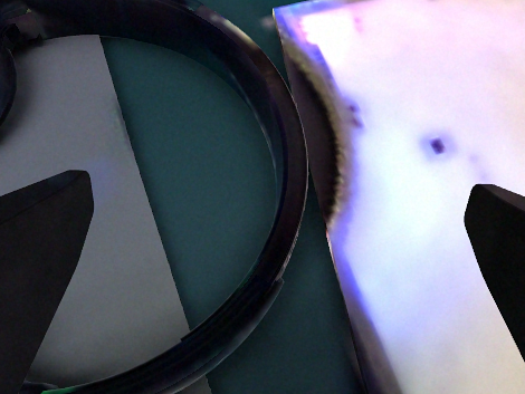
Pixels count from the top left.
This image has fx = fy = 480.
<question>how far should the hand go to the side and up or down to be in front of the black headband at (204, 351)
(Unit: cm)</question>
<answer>2.2 cm to the left and 5.8 cm down.</answer>
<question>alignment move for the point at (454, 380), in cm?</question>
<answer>6.2 cm to the right and 8.2 cm down.</answer>
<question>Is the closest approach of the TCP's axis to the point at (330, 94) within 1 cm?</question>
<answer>Nope.</answer>
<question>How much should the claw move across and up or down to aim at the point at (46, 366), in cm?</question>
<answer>8.1 cm to the left and 8.0 cm down.</answer>
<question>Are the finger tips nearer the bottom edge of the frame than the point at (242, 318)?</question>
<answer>Nope.</answer>
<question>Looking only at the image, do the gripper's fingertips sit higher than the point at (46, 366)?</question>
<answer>Yep.</answer>
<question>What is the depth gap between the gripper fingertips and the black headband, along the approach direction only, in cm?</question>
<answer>1.0 cm.</answer>
